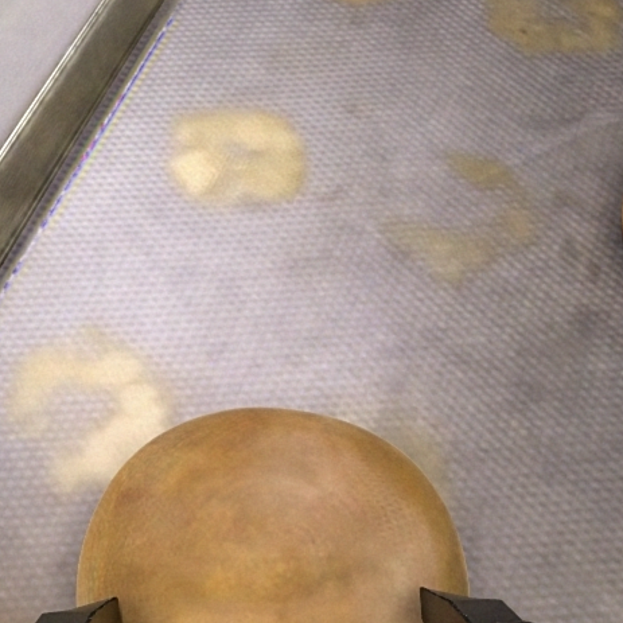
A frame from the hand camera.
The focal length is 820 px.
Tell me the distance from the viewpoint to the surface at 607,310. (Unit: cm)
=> 32.1 centimeters
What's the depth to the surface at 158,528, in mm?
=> 225 millimeters
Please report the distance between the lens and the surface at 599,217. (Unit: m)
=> 0.341 meters
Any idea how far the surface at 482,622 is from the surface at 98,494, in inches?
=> 5.7 inches
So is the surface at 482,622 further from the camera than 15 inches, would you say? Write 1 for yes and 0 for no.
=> 0
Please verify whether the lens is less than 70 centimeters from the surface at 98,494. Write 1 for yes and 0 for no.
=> 1
